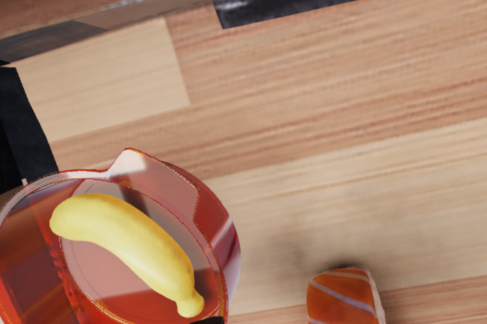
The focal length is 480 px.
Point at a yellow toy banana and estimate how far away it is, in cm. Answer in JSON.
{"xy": [169, 277], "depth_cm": 17.9}
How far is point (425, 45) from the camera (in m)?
0.159
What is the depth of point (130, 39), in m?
0.172
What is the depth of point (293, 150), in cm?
17.7
